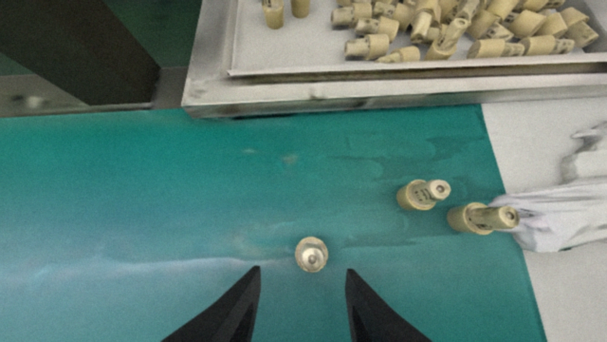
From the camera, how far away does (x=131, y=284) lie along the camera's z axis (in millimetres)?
147

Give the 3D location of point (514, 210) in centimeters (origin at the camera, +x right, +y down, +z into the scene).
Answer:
(12.9, 2.4, 12.0)

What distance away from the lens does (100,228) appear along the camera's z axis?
0.16 meters

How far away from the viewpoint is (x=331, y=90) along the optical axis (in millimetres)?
168

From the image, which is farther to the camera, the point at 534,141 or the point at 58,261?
the point at 534,141

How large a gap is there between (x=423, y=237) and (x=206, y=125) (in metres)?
0.21

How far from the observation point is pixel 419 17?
17.9cm

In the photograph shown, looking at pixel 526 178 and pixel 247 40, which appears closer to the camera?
pixel 526 178

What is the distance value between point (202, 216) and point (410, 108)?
0.689ft

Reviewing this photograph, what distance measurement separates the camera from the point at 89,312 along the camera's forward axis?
142 millimetres

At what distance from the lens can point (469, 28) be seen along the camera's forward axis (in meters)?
0.20

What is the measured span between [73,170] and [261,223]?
0.17 m

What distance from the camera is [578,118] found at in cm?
18.2

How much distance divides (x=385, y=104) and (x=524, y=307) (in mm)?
183

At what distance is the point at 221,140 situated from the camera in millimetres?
180

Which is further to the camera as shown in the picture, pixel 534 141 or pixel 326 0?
pixel 326 0

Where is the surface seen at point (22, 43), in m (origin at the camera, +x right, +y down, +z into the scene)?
(-0.187, -0.085, 0.130)
